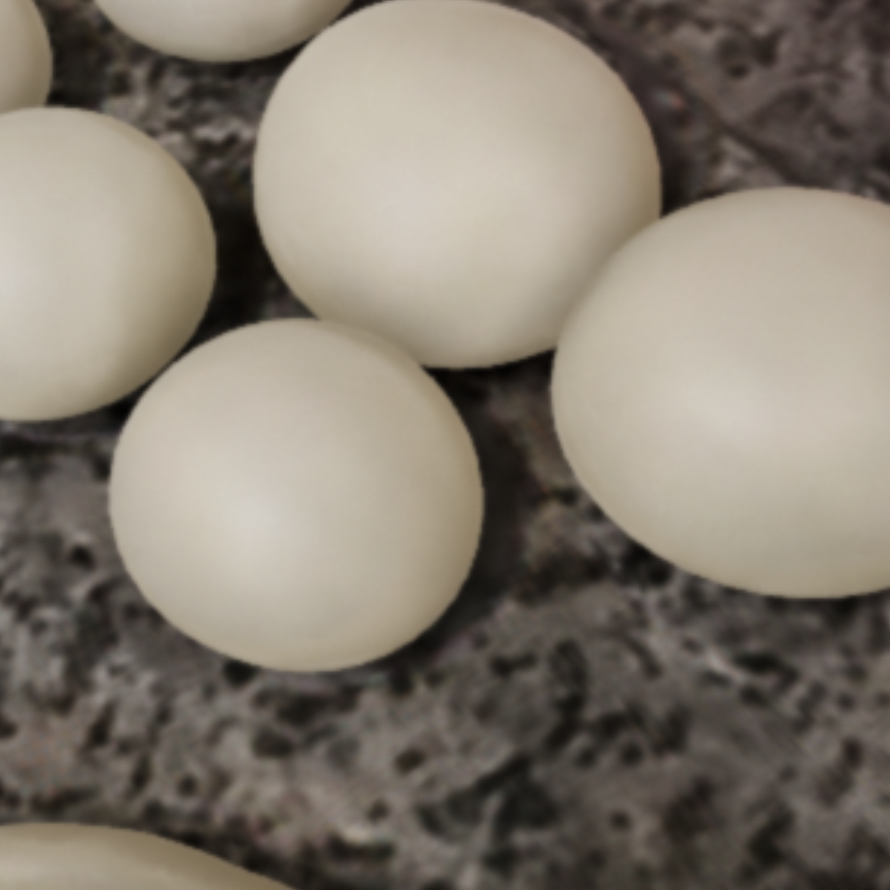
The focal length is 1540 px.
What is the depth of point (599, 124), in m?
0.229
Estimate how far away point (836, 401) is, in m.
0.197
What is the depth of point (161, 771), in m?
0.218
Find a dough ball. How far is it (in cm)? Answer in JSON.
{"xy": [798, 412], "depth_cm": 19.8}
